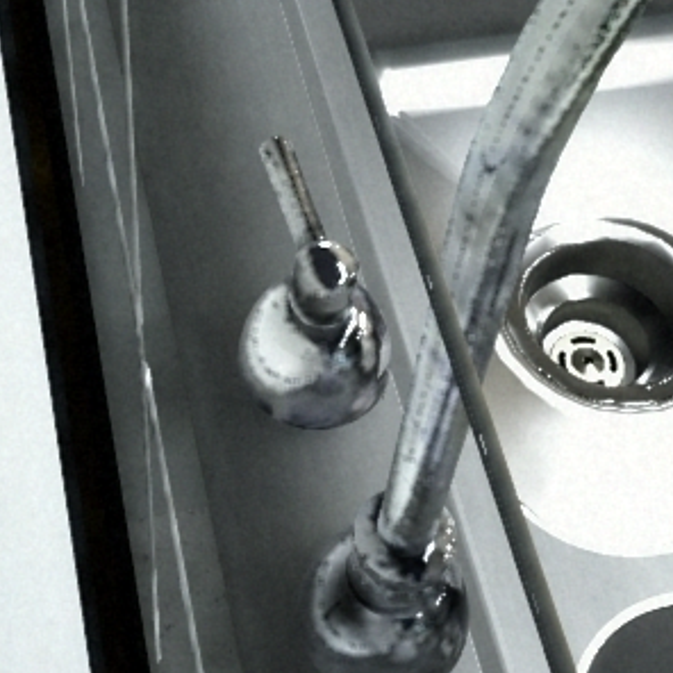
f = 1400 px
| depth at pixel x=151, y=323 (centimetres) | 53.7 |
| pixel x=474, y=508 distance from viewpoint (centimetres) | 51.0 |
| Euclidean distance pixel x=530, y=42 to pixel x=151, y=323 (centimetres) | 30.6 |
